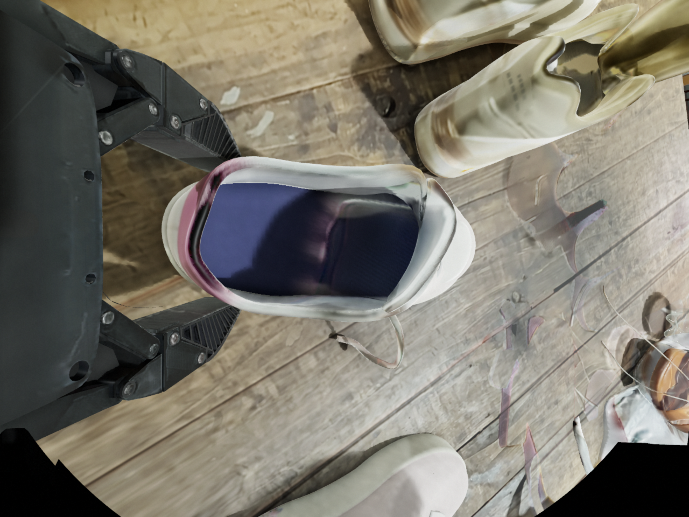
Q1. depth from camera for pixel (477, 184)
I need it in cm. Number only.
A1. 32.2

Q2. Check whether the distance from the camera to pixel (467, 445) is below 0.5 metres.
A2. yes

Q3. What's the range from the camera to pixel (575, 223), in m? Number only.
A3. 0.386

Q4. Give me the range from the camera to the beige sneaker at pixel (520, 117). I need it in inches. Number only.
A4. 8.3

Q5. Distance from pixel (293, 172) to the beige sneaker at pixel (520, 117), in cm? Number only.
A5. 17.5

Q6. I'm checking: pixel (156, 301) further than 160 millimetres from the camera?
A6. yes

